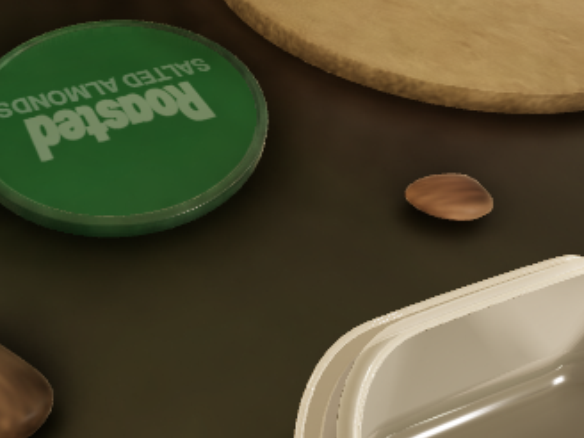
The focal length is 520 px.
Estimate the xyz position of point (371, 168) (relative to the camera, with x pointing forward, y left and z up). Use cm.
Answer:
(15.4, -2.0, 1.5)

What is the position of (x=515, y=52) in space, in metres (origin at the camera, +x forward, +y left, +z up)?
(0.185, -0.069, 0.056)

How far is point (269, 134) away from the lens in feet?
0.505

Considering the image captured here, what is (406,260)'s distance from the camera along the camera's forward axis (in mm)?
137

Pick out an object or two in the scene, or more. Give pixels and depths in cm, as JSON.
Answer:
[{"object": "green round lid", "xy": [77, 148], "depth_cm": 12.9}, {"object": "round tan board", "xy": [406, 31], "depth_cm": 18.4}]

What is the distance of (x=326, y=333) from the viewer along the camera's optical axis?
12.1 cm

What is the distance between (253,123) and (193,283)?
5.2 cm

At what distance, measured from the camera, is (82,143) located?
13.1 cm

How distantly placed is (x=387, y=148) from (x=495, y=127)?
37 millimetres

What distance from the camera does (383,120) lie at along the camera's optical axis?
0.549 feet

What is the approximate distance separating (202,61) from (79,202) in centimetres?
6.7

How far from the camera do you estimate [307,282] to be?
127 mm

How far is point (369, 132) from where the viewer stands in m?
0.163

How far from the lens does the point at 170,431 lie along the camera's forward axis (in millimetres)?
102

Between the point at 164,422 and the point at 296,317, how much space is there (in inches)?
1.40
